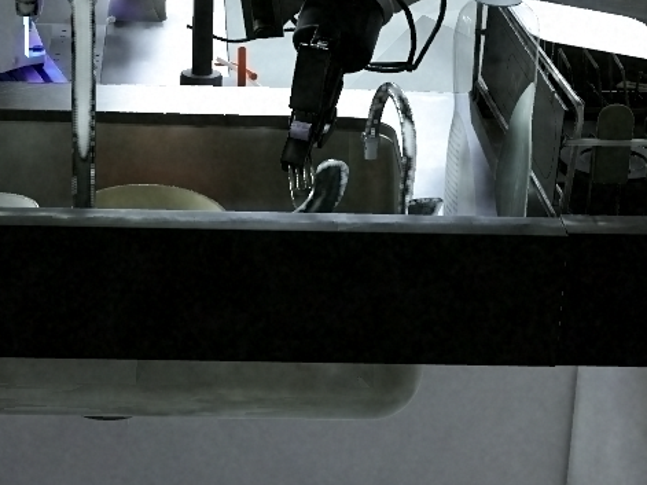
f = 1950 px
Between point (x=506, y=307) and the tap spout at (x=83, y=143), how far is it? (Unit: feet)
approximately 1.1 feet

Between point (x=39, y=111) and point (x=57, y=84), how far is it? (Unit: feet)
approximately 0.3 feet

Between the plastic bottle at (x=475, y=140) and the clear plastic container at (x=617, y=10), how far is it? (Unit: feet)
approximately 1.1 feet

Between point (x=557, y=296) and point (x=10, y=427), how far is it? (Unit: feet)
approximately 2.9 feet

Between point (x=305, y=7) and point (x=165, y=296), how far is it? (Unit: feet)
approximately 1.5 feet

